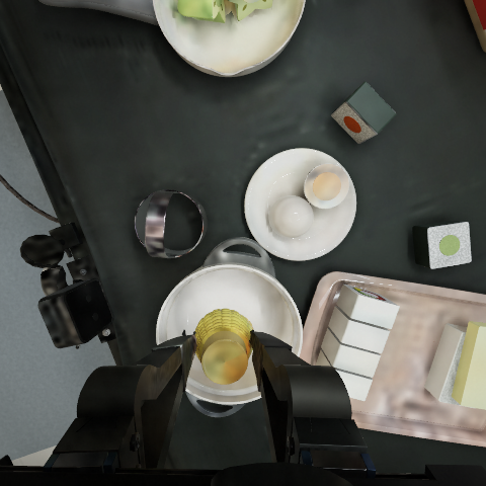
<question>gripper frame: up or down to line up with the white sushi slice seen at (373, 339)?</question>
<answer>Down.</answer>
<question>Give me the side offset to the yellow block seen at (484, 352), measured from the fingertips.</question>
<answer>0.221 m right.</answer>
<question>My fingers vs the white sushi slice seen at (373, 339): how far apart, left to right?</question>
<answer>0.123 m right.</answer>
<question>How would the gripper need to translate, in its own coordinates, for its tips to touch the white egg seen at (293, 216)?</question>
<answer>0.055 m right, 0.070 m up and 0.077 m forward.</answer>
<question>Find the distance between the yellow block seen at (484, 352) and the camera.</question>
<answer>0.248 m.</answer>
